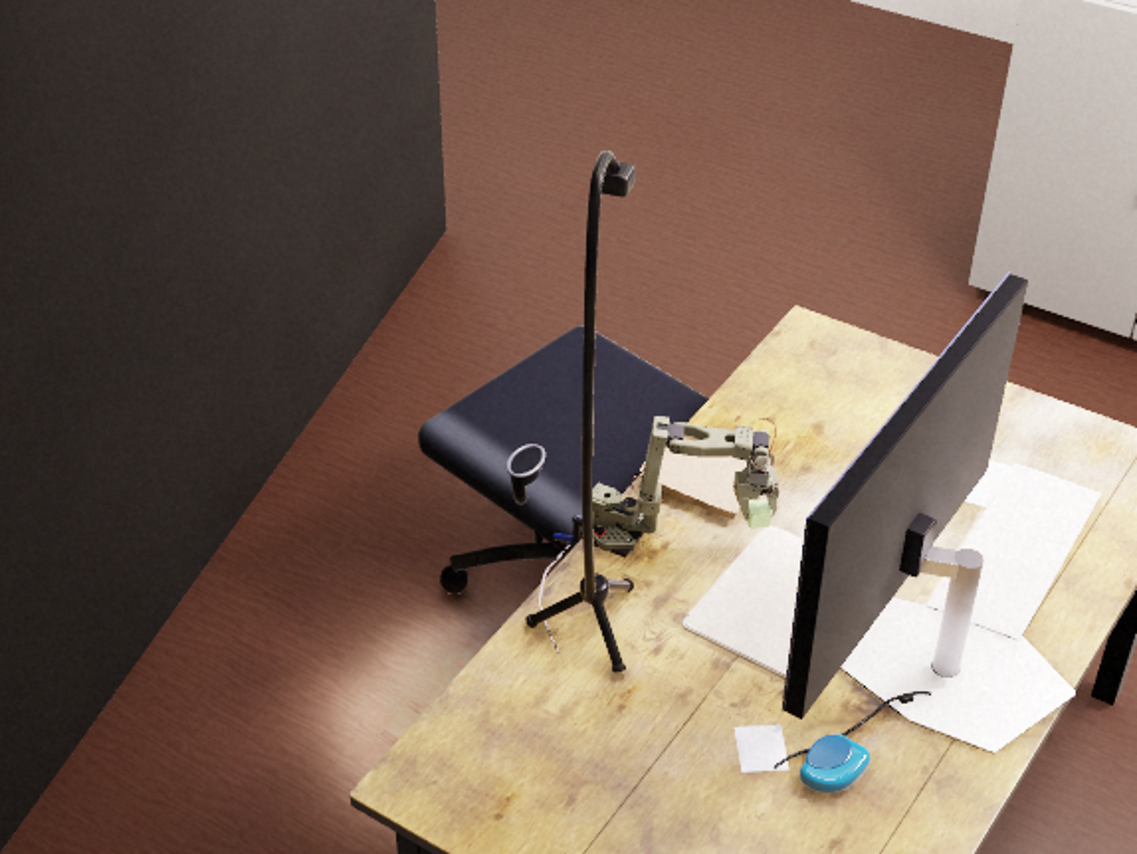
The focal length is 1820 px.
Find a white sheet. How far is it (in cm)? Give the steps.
Pixel: (1040, 508)
Endpoints: (976, 525), (1057, 570)
Size in pixels = √((1057 − 976)² + (570 − 525)²) = 93 px
Real size ≈ 14.9 cm
Depth = focal length × real size / size in pixels = 1820 × 14.9 / 93 = 291.6 cm
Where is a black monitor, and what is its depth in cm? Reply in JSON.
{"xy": [850, 555], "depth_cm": 245.7}
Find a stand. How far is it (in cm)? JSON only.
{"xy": [620, 177], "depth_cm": 246.5}
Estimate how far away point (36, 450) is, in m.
3.20
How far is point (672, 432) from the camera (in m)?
2.92
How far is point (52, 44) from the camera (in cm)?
294.9
